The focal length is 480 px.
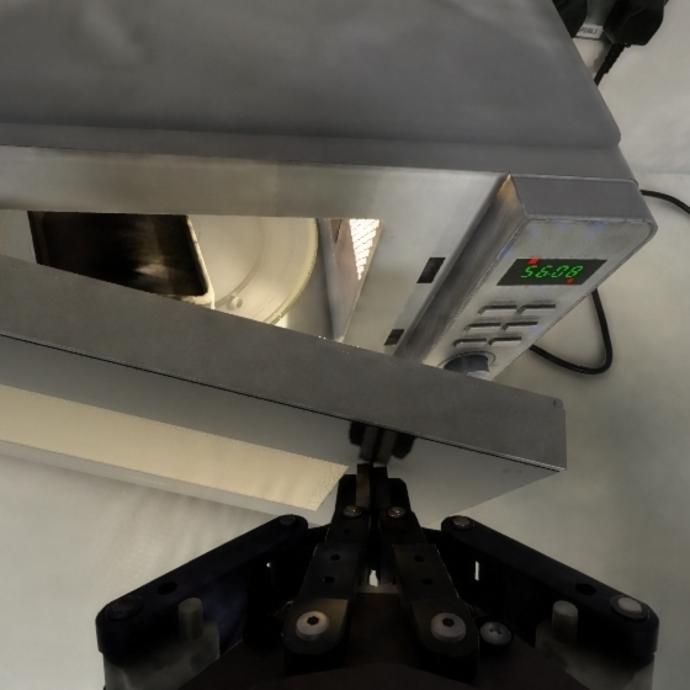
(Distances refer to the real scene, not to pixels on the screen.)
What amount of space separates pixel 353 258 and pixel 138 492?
0.779ft

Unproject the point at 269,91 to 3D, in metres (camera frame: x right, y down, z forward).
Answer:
(-0.034, -0.114, 0.217)

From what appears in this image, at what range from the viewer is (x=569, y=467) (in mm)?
435

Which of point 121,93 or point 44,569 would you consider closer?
point 121,93

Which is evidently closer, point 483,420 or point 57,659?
point 483,420

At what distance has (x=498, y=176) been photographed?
225 millimetres

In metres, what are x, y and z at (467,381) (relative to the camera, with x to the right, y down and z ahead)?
(0.043, 0.013, 0.166)

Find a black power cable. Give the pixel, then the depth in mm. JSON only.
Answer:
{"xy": [541, 353], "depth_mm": 479}

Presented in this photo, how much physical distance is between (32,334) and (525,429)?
0.517ft

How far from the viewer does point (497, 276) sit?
0.836ft

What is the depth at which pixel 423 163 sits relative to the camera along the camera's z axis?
0.709 feet

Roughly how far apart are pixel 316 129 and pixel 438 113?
63mm

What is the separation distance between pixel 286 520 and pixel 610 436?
1.373 feet

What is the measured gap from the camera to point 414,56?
0.817ft

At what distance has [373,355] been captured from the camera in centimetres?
16.4

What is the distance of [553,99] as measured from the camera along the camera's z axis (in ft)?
0.831

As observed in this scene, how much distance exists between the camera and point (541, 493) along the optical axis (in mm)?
420

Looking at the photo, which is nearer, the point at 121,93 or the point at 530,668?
the point at 530,668
